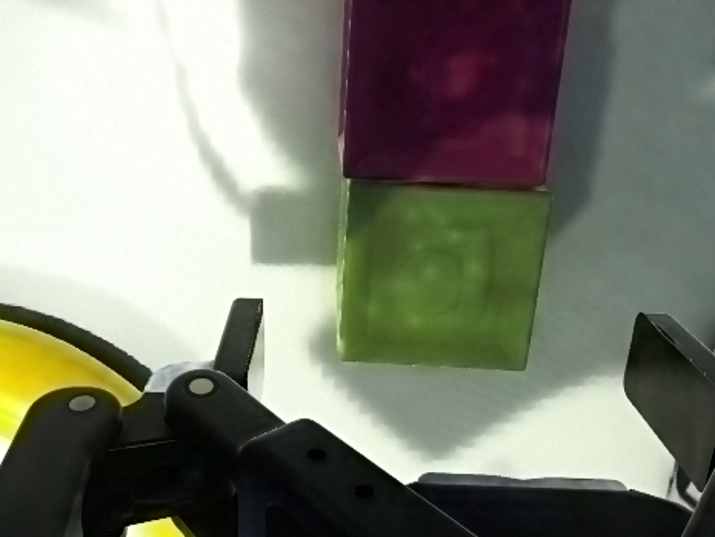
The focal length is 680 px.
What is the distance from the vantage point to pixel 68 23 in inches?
8.29

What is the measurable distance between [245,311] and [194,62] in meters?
0.108

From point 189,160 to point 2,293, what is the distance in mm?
87

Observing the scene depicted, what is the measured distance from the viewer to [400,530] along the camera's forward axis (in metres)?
0.081

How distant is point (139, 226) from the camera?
236 mm

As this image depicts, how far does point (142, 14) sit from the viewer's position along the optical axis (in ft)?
0.692

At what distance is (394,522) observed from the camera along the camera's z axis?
82 millimetres

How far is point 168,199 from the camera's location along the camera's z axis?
233 millimetres

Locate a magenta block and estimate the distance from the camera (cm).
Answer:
[452,116], 17.7 cm

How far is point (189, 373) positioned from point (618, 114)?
0.177 metres

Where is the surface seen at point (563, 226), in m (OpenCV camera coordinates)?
(0.071, -0.015, 0.245)

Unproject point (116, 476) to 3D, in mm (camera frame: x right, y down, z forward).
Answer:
(-39, 32, 107)

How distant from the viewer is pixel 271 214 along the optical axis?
0.237 m

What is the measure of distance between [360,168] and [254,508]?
0.103m

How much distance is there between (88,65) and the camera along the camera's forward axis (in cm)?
21.5
